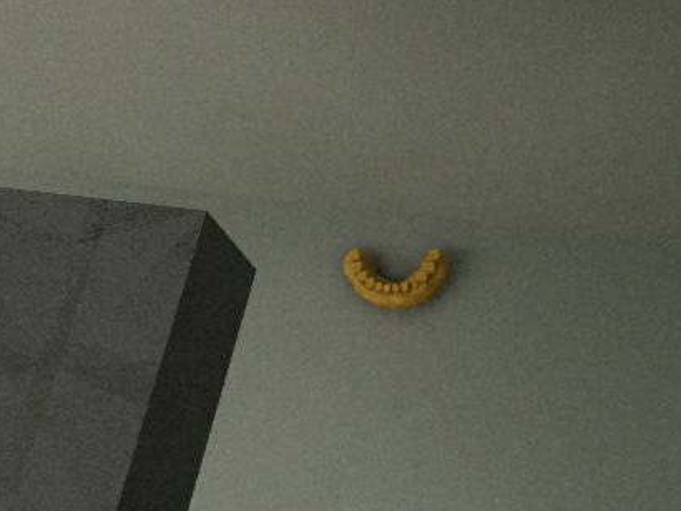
- Is the gap between the camera and the yellow dental model at column 366, row 287 smaller than 200 cm? Answer yes or no.
- Yes.
- Can you tell how far the surface at column 102, row 171 is from the camera? Use a full sentence.
- The estimated depth of the surface at column 102, row 171 from the camera is 95.0 cm.
- Which is nearer in depth, the surface at column 188, row 472 or the surface at column 137, row 178? Use a full sentence.
- In this photo, of the surface at column 188, row 472 and the surface at column 137, row 178, the one closer to the camera is the surface at column 188, row 472.
- I want the one farther from the camera, the surface at column 537, row 219 or the surface at column 646, row 72. Use a full sentence.
- Of the surface at column 537, row 219 and the surface at column 646, row 72, the camera is farther from the surface at column 537, row 219.
- In the actual world, the yellow dental model at column 366, row 287 is how far from the surface at column 538, row 221? Use a full sentence.
- From the yellow dental model at column 366, row 287 to the surface at column 538, row 221 it is 10.8 cm.
- Can you measure the surface at column 188, row 472 to the surface at column 137, row 178? Use a full sentence.
- In the real scene, the surface at column 188, row 472 and the surface at column 137, row 178 are separated by 59.1 cm, point to point.
- Let me know the depth of the surface at column 538, row 221. Use a full sentence.
- The estimated depth of the surface at column 538, row 221 from the camera is 86.7 cm.
